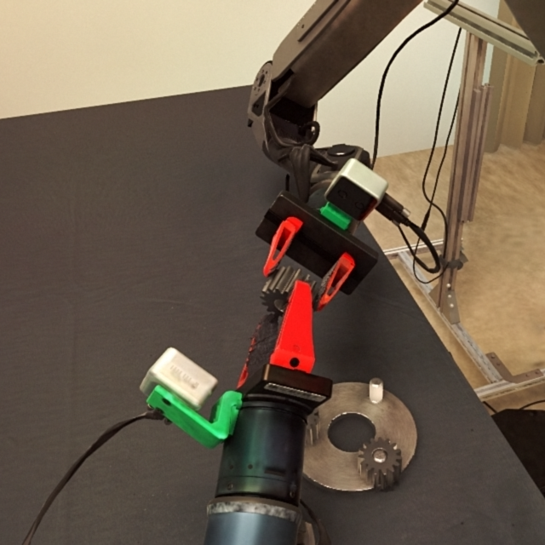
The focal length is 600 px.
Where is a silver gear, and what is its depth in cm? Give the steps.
Position in the image: (387, 471)
Endpoints: (379, 437), (379, 484)
Span in pixels = 484 - 437 = 47 px
Physical span ~ 4.4 cm
Distance = focal length * physical span / span in pixels = 600 * 4.4 / 47 = 56.2 cm
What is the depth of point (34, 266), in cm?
88.4
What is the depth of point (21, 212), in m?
1.004
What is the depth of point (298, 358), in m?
0.411
